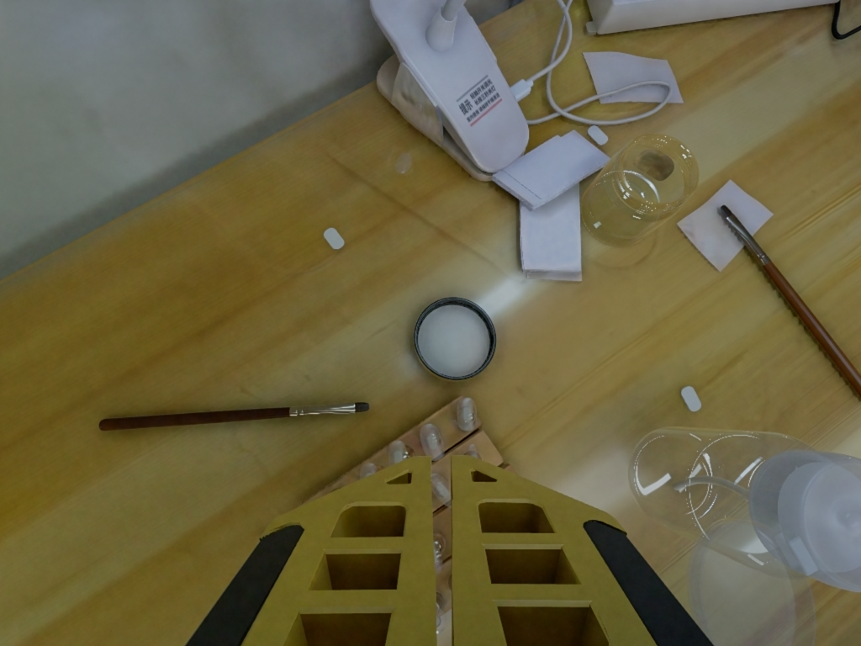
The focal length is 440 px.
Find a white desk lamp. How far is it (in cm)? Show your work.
Location: (456, 93)
Opposite edges: (401, 115), (487, 43)
Span in pixels = sqrt((487 - 401)^2 + (115 - 43)^2) = 112 px
Real span: about 6.8 cm
Depth = focal length * real span / span in pixels = 440 * 6.8 / 112 = 26.7 cm
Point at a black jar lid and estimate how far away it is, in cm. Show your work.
Location: (466, 341)
Opposite edges: (454, 297), (454, 381)
Span in pixels = 381 - 297 = 84 px
Real span: about 5.1 cm
Depth = focal length * real span / span in pixels = 440 * 5.1 / 84 = 26.7 cm
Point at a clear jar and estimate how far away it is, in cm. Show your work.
Location: (644, 168)
Opposite edges: (608, 160), (668, 219)
Span in pixels = sqrt((668 - 608)^2 + (219 - 160)^2) = 84 px
Real span: about 4.8 cm
Depth = focal length * real span / span in pixels = 440 * 4.8 / 84 = 25.1 cm
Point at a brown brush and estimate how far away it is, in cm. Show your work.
Location: (219, 417)
Opposite edges: (98, 425), (368, 406)
Span in pixels = sqrt((368 - 98)^2 + (425 - 406)^2) = 271 px
Real span: about 15.2 cm
Depth = focal length * real span / span in pixels = 440 * 15.2 / 271 = 24.7 cm
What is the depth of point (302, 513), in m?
0.070
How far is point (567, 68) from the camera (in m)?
0.313
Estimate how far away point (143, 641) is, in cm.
23.4
